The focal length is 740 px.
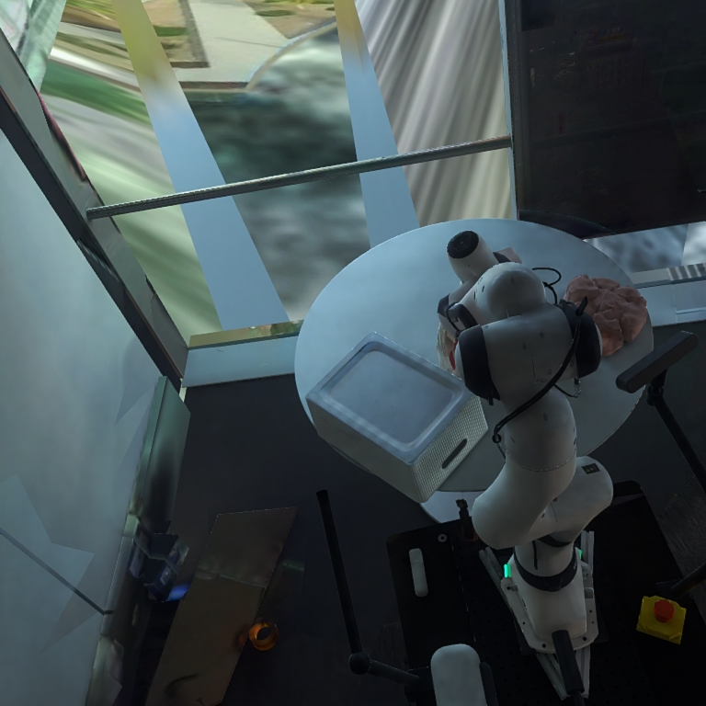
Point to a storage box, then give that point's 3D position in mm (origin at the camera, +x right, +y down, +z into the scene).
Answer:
(381, 398), at (69, 112, 1810)

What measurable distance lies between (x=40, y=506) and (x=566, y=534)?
1.46m

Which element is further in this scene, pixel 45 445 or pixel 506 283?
pixel 45 445

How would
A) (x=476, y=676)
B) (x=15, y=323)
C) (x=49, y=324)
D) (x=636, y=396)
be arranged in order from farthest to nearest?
(x=49, y=324) > (x=15, y=323) > (x=636, y=396) > (x=476, y=676)

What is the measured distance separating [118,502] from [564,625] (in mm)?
1599

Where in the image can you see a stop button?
(654,613)

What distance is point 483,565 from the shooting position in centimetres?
163.5

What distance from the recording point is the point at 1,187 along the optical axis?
206.9 cm

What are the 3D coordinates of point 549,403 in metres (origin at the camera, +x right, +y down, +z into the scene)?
(0.286, 0.073, 1.070)

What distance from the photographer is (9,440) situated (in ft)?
6.42

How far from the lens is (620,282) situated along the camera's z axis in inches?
82.49

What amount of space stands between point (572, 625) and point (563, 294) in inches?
39.12

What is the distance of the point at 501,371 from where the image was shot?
1.08 meters

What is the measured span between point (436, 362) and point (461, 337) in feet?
3.09

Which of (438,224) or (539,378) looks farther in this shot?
(438,224)

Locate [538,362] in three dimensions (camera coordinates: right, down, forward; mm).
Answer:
(269, 14, 1067)

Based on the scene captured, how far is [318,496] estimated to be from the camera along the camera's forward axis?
1403 mm

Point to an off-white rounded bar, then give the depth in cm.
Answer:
[418,574], 163.6 cm

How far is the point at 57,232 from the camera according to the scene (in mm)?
2328

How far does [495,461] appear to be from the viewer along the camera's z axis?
71.17 inches
